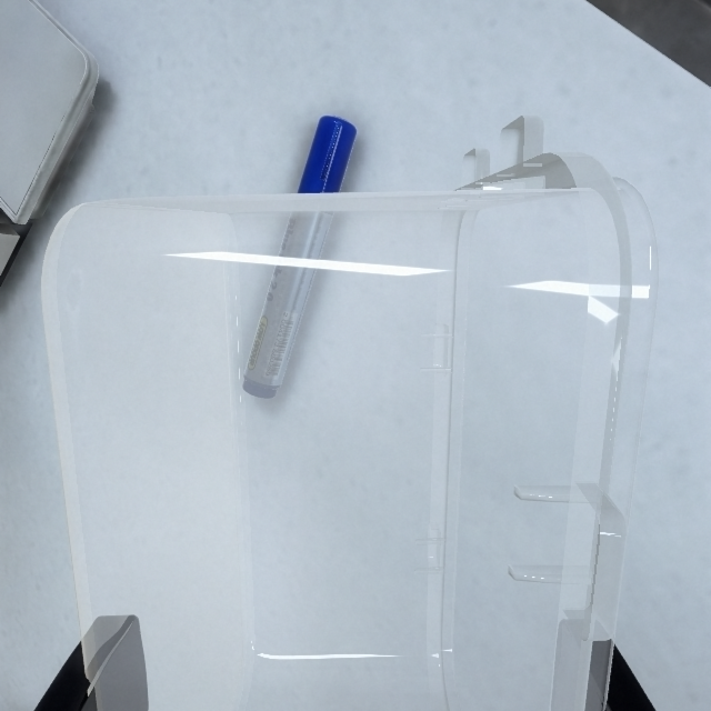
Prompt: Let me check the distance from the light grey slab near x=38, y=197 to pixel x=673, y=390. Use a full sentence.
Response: The vector from the light grey slab near x=38, y=197 to pixel x=673, y=390 has a length of 32.2 centimetres.

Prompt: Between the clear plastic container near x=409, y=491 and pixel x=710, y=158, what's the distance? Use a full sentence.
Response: The real-world distance between the clear plastic container near x=409, y=491 and pixel x=710, y=158 is approximately 19.0 centimetres.

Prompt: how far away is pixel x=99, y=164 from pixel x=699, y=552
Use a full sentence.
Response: distance from pixel x=699, y=552 to pixel x=99, y=164 is roughly 33.6 centimetres

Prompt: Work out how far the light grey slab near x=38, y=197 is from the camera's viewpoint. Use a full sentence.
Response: From the lens, the light grey slab near x=38, y=197 is about 30.9 centimetres away.

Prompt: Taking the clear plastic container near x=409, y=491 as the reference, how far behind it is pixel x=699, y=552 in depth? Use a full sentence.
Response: The depth gap between the clear plastic container near x=409, y=491 and the farther pixel x=699, y=552 is 13.5 centimetres.

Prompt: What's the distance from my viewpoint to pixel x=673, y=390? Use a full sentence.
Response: The range from the camera to pixel x=673, y=390 is 20.8 centimetres.

